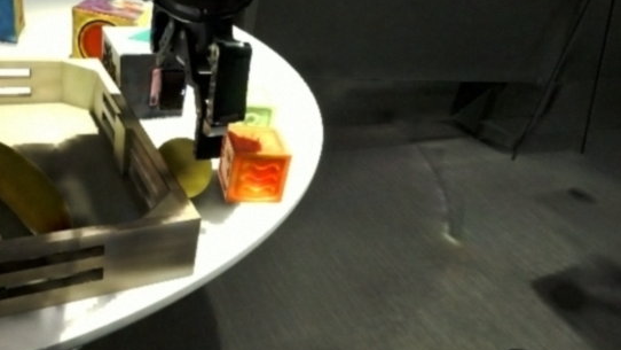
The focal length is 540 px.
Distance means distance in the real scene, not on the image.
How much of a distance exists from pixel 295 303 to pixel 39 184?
1130 mm

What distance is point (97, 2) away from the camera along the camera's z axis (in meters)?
0.653

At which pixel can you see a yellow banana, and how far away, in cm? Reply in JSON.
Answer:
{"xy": [41, 197], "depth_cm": 38.2}

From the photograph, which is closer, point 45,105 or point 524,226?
point 45,105

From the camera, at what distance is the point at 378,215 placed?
6.336ft

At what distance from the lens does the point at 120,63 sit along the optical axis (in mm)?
538

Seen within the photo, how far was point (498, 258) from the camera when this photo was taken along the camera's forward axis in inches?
73.41

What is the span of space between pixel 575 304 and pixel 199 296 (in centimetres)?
117.6

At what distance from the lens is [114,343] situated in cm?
121.6

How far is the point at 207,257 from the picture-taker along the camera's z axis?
1.394 feet

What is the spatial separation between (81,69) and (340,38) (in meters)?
1.530

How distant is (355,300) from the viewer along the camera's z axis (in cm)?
152.4

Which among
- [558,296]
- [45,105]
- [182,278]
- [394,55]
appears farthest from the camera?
[394,55]

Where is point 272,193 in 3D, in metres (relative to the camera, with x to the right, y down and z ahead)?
(-0.036, 0.017, 0.506)

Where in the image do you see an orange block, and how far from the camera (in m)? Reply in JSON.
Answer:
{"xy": [249, 168], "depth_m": 0.483}

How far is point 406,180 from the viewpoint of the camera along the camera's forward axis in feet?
7.217

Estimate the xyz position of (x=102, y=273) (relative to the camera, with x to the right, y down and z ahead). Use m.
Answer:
(-0.139, 0.066, 0.359)

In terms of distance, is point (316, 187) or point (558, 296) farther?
point (316, 187)

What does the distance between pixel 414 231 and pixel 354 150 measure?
1.820 feet
